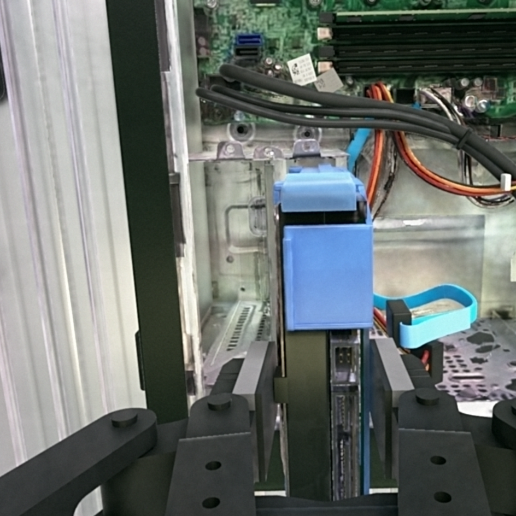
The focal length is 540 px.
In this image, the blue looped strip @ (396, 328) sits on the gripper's right.
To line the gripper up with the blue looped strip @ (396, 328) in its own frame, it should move 3.2 centimeters to the right and 1.2 centimeters down.
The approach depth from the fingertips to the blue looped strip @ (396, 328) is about 7.7 centimeters.
